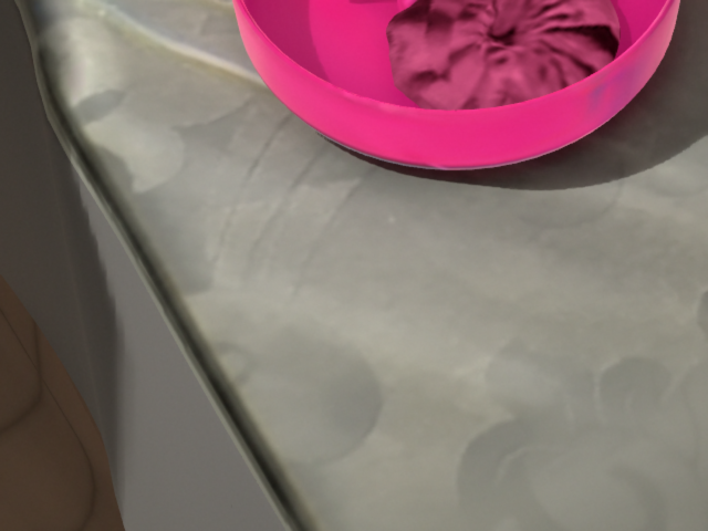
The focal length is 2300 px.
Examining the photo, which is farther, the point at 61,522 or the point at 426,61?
the point at 61,522

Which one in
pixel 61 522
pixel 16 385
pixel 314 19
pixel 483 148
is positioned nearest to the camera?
pixel 483 148

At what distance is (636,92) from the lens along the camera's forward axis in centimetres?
47.7

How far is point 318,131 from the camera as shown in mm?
478

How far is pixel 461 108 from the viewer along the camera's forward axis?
0.475m

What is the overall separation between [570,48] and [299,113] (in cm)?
5.8

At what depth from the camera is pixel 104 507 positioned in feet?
2.427

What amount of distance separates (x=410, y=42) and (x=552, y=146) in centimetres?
3.9

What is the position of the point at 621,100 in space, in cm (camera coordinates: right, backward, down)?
(5.5, -47.2, -3.4)

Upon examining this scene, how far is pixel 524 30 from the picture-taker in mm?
486

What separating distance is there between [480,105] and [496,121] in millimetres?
18

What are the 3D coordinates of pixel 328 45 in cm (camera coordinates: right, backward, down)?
(-0.6, -49.2, -4.7)

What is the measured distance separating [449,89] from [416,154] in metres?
0.018

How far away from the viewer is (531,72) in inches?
18.76

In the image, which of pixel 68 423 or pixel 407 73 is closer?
pixel 407 73

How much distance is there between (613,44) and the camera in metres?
0.483

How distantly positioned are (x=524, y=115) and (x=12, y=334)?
0.961 feet

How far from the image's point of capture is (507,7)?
48.9 cm

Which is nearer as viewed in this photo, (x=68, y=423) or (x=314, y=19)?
(x=314, y=19)

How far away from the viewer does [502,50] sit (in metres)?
0.481

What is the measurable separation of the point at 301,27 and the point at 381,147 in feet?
0.138

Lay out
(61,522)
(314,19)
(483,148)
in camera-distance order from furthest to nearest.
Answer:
(61,522)
(314,19)
(483,148)

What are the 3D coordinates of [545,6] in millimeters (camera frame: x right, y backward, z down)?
(41, -487, -55)
